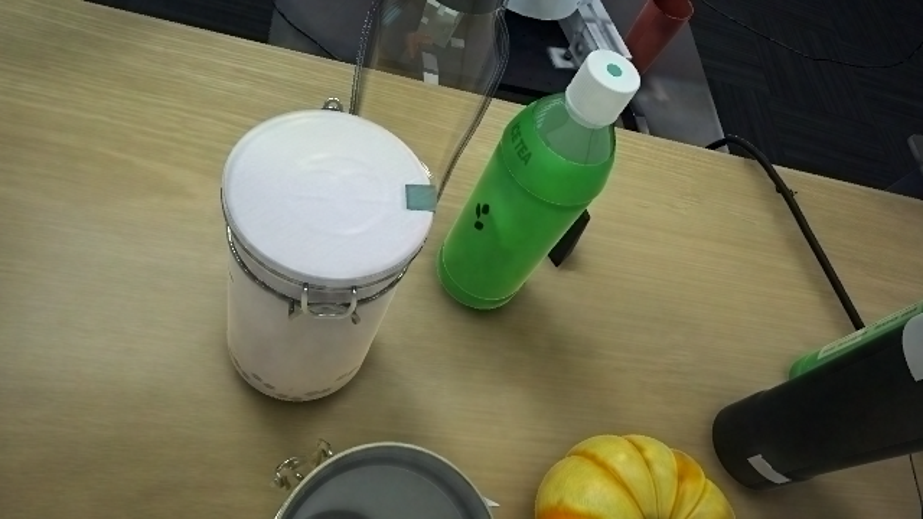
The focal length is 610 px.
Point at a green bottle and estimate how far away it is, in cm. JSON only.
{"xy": [537, 152], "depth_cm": 32.7}
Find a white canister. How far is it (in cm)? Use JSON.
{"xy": [325, 271], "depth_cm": 24.8}
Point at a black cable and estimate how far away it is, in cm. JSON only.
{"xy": [827, 271], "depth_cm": 57.6}
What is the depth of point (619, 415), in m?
0.450
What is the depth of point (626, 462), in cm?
36.1
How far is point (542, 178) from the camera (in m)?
0.331
